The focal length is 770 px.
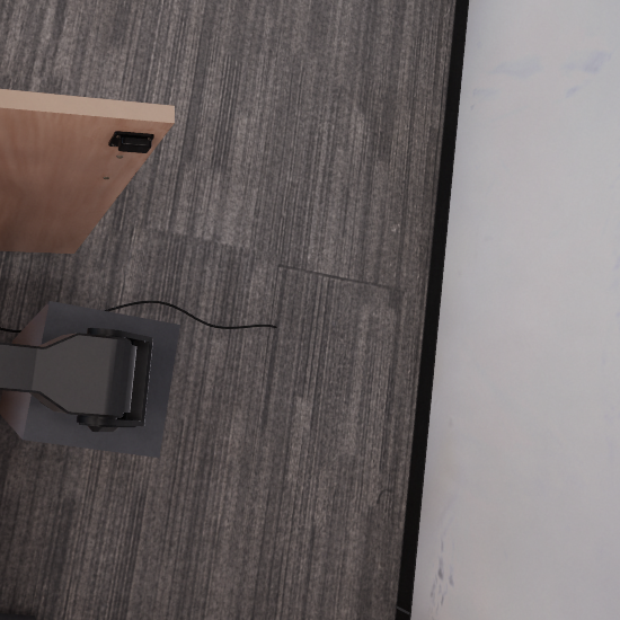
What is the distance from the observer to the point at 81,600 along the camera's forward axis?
58.09 inches

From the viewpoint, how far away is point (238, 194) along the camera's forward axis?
1684 millimetres

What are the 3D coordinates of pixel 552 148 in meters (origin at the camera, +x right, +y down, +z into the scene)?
(0.471, -0.320, 1.546)

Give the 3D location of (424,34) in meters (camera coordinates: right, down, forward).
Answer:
(0.285, -0.696, 1.931)

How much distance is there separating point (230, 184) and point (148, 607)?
2.916 feet

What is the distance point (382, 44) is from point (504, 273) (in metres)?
0.668

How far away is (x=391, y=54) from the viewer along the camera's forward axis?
1885 millimetres

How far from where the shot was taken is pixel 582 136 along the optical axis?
4.844 ft

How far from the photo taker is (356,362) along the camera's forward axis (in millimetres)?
1766

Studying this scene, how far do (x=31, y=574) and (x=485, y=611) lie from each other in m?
0.850

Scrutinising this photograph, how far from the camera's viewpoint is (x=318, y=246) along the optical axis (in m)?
1.754

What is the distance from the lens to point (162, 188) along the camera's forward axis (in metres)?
1.613

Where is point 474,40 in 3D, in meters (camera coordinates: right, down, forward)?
(0.395, -0.658, 1.879)

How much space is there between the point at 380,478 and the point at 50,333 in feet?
3.749

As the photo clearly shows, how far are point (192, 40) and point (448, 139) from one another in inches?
26.26

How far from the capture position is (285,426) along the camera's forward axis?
1.681 metres

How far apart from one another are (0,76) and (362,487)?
1.173 m

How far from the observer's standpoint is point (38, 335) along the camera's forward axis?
2.652 ft
